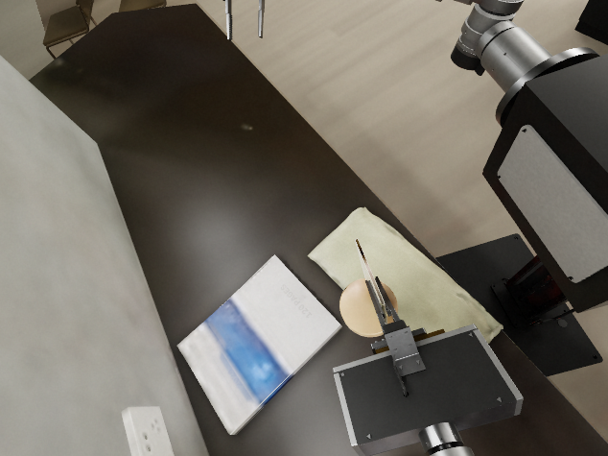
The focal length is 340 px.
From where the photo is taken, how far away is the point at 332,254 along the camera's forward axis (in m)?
0.79

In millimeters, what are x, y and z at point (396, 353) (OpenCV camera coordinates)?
(96, 132, 372)

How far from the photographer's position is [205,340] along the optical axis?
2.460ft

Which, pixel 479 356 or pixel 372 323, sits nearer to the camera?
pixel 479 356

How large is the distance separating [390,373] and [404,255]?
17.00 inches

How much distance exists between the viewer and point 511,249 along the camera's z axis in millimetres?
1429

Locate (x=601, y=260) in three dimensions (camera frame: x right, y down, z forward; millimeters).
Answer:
(388, 42, 474)

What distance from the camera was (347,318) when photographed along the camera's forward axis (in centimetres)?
62.8

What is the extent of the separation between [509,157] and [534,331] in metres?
0.98

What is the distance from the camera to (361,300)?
637 mm

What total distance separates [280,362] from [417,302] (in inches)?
12.04

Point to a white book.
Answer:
(242, 333)

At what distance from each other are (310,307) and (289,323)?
55 mm

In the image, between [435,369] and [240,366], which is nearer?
[435,369]

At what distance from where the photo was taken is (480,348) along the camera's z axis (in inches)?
14.18

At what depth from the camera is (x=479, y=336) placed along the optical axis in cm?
36.8

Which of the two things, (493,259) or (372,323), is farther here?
(493,259)

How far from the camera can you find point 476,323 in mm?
690
